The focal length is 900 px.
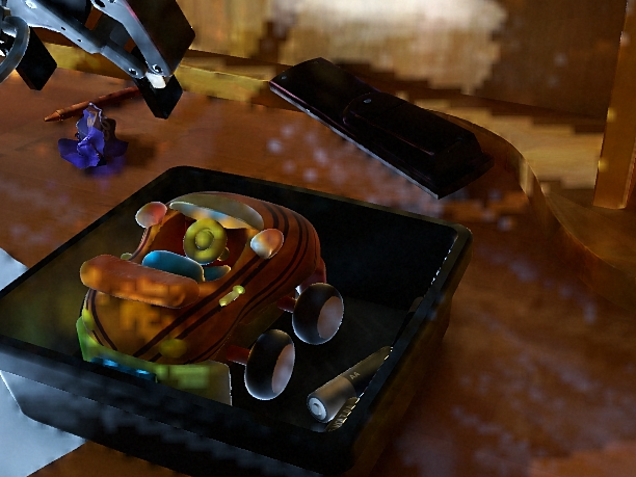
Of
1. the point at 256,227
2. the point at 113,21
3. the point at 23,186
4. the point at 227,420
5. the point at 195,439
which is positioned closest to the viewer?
the point at 227,420

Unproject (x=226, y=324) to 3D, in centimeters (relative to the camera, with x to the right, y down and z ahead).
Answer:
(-3.7, 3.5, 36.4)

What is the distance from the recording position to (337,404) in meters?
0.377

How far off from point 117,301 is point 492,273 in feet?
0.732

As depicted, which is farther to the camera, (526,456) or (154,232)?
(154,232)

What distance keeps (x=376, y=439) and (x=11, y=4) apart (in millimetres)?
284

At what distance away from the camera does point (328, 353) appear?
423mm

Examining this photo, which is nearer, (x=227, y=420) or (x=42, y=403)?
(x=227, y=420)

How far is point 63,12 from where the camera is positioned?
0.440m

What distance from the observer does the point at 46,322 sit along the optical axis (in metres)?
0.402

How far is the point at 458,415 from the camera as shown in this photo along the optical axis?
1.297 feet

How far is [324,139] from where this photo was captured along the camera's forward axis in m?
0.655

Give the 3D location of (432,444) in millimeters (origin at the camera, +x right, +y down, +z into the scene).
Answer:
(48, 87, 379)

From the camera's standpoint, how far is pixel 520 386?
0.413m

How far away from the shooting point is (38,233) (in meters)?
0.532

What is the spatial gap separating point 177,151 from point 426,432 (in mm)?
323

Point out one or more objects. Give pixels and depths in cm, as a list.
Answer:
- toy car (241, 271): 37.9 cm
- crayon (116, 95): 70.8 cm

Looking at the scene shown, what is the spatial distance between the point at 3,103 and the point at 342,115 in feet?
0.896
